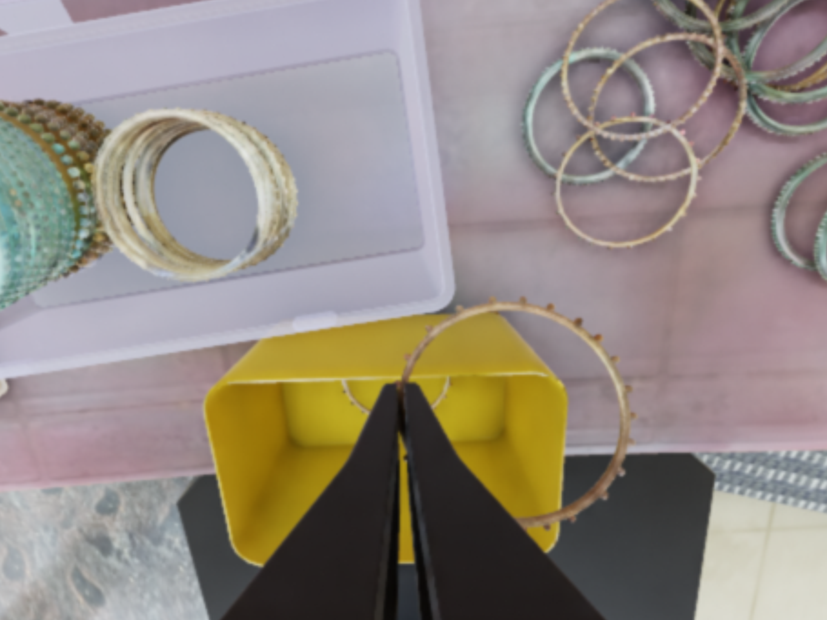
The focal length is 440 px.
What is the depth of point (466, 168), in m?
0.198
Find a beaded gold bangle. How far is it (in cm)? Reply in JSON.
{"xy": [715, 28], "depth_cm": 16.1}
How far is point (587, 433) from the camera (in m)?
0.238
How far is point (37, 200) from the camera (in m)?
0.143
